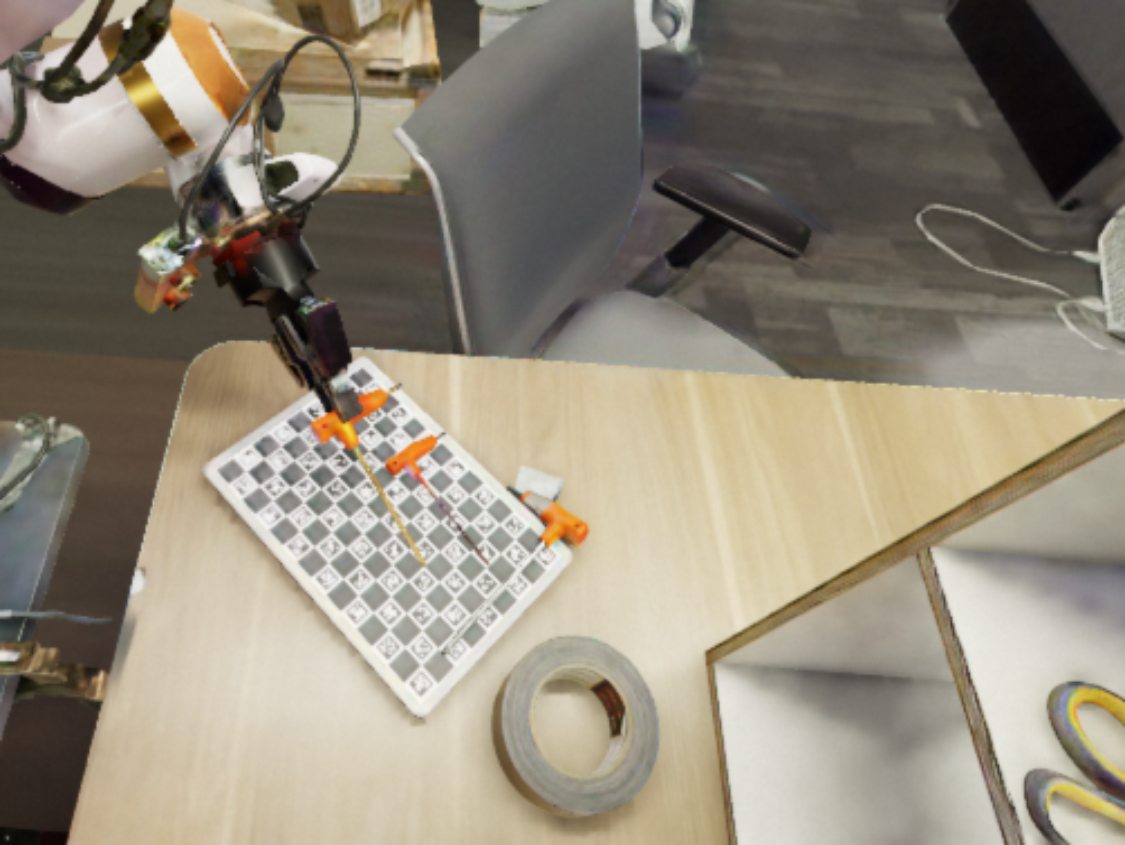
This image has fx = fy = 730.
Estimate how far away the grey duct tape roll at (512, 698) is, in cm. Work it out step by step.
True span ≈ 13.4 cm
Edges: (499, 764), (649, 689)
Span in pixels = √((649 − 499)² + (764 − 689)²) = 168 px
Depth = focal length × true span / span in pixels = 730 × 13.4 / 168 = 58.2 cm
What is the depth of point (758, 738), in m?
0.616
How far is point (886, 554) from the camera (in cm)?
43.6
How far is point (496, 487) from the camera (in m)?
0.714
